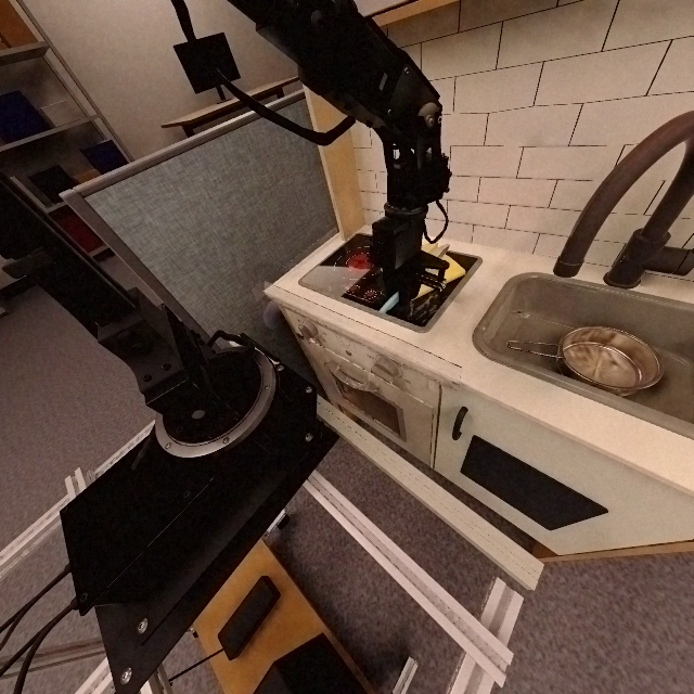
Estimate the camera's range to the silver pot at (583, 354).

about 365 mm

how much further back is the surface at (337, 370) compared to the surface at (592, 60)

about 282 mm

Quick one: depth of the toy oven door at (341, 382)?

about 652 mm

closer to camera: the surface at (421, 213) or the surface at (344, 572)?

the surface at (421, 213)

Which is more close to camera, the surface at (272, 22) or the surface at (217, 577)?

the surface at (272, 22)

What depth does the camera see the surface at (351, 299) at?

about 446 mm

